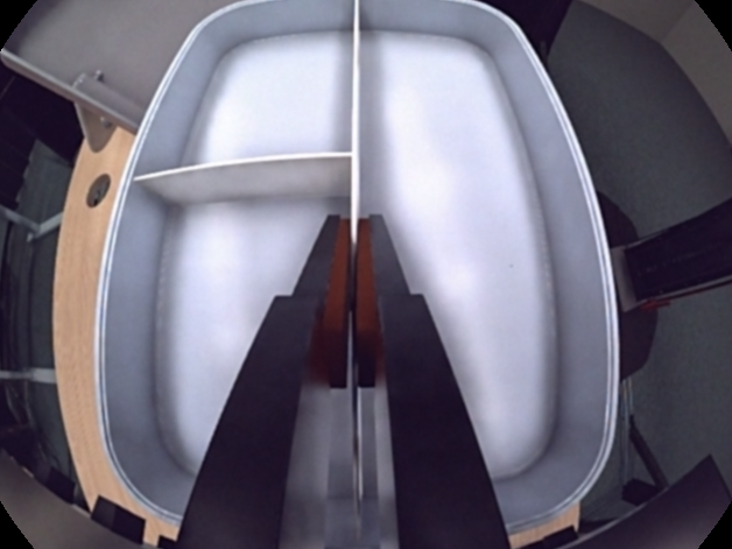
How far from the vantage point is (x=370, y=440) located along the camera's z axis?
8.2 centimetres

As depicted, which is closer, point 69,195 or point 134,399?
point 134,399

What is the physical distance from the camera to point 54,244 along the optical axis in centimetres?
89.1

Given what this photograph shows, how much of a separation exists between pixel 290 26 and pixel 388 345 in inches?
6.52

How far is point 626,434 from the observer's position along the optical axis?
74.8cm

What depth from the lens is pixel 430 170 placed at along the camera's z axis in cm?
10.1

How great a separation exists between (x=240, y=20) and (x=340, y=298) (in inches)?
6.25

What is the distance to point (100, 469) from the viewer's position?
0.190m

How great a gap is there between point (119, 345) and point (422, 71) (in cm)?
16.2

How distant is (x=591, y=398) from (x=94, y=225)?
1.524ft

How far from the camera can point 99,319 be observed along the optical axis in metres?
0.062

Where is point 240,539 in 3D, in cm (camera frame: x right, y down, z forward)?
(-0.8, 1.8, 1.3)

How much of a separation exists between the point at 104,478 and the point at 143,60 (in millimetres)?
415

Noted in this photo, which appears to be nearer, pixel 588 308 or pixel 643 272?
pixel 588 308

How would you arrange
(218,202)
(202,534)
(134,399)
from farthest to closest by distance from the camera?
1. (218,202)
2. (134,399)
3. (202,534)

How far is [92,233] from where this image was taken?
0.256 metres

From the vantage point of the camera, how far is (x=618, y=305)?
571 mm

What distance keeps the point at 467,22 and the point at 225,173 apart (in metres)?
0.142

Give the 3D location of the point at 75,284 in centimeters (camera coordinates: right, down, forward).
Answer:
(-36.0, 1.2, 24.0)

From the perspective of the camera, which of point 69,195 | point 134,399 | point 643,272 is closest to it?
point 134,399

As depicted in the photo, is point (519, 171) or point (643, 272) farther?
point (643, 272)

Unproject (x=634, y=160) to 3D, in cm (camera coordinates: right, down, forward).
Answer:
(151.7, -64.8, 109.2)

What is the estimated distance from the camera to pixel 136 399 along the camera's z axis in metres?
0.072
